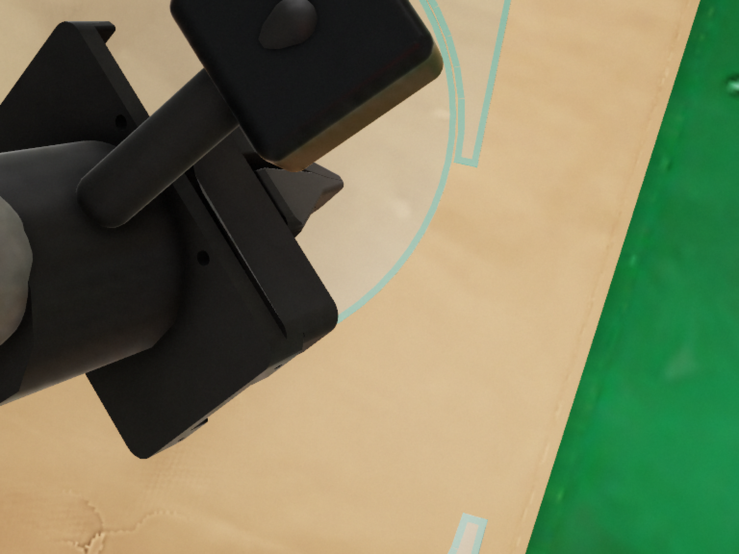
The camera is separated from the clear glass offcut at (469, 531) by 12.9 inches.
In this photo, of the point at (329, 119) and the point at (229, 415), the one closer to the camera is the point at (329, 119).
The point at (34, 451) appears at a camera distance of 13.1 inches.
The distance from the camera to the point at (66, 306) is 8.3 inches.
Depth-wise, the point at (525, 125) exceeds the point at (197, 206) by 4.5 inches.
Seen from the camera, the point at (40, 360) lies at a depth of 8.3 inches.
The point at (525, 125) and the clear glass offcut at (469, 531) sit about 5.7 inches from each other.
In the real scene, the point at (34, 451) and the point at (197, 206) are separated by 5.7 inches, point to point.
